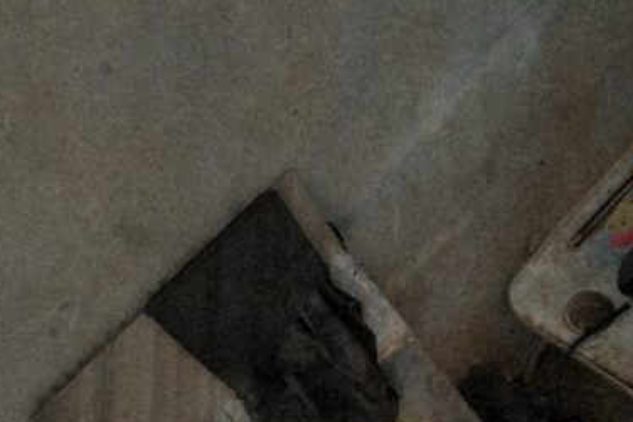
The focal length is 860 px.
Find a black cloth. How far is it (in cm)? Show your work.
Position in the image: (298, 360)
Edge pixels: (235, 395), (345, 292)
Size in the image = √((345 − 235)² + (395 − 292)²) = 151 px
True size ≈ 16.8 cm
Depth = focal length × true size ÷ size in the image = 860 × 16.8 ÷ 151 = 95.7 cm
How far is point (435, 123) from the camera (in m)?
1.120
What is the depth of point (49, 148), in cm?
75.7
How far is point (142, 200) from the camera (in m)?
0.849
